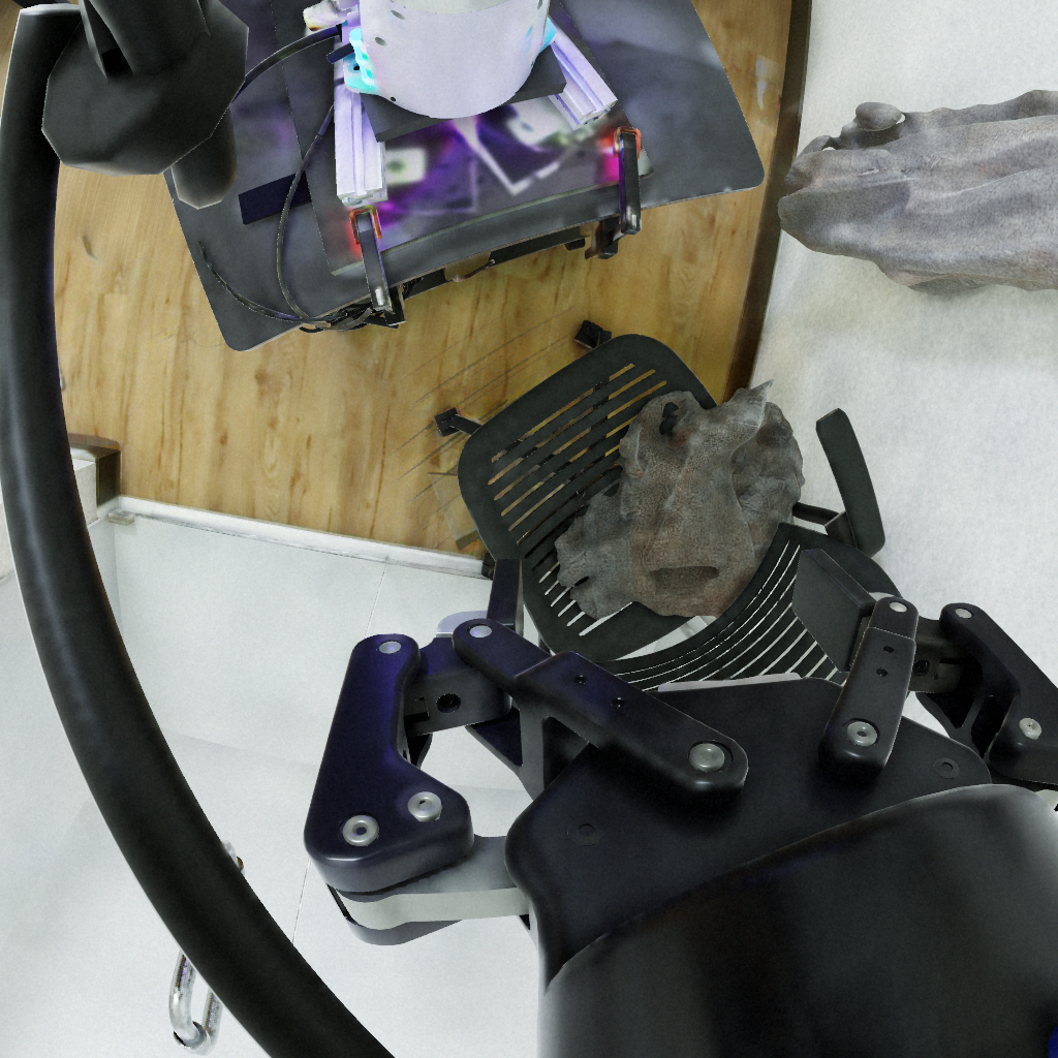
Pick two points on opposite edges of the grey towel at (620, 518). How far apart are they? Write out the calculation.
Physical size ≈ 37.9 cm
Endpoints: (580, 609), (677, 390)
Size in the image = √((677 - 580)² + (609 - 390)²) = 240 px
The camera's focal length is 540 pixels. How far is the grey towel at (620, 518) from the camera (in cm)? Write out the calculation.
Distance = focal length × physical size / size in the image = 540 × 37.9 / 240 = 85.3 cm
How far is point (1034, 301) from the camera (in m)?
0.438
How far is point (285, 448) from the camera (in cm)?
119.0
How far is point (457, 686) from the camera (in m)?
0.109
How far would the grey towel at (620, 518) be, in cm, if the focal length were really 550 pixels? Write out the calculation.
Distance = focal length × physical size / size in the image = 550 × 37.9 / 240 = 86.9 cm
